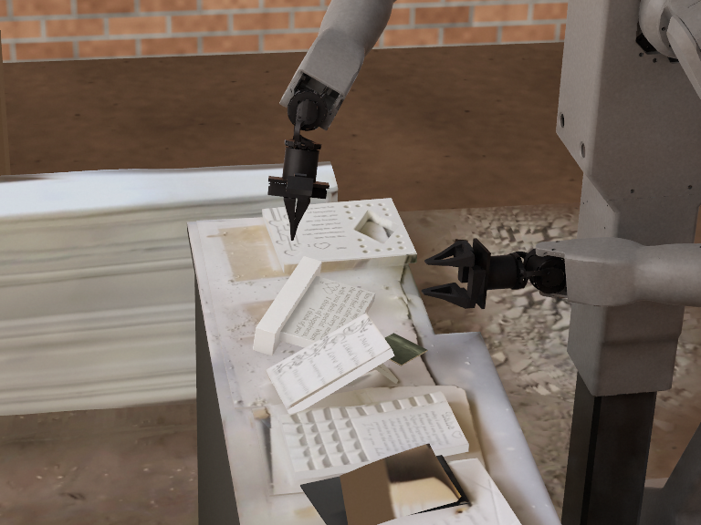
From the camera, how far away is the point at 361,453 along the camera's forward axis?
2812 mm

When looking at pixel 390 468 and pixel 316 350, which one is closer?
pixel 390 468

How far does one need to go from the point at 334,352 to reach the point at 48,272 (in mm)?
1509

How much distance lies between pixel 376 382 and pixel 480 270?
0.254m

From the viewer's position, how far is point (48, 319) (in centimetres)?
438.5

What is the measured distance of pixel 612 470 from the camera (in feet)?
11.426

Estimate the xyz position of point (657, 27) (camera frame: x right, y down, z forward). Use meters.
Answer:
(0.493, -0.377, 2.939)

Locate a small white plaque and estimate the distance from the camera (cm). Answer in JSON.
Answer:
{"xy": [325, 356], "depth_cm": 297.2}

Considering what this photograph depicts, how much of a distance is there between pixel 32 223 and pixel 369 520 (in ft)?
5.947

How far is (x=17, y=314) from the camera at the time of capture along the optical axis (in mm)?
4370

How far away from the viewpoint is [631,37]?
2.997 m

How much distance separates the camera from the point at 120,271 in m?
4.344

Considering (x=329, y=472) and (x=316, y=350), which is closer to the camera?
(x=329, y=472)

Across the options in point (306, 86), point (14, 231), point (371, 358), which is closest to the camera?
point (371, 358)

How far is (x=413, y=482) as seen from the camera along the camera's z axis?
2687mm

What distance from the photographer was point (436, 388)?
2.993 meters

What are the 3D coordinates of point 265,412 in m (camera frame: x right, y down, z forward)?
(-0.136, 0.240, 2.927)

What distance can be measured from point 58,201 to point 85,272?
0.724 feet
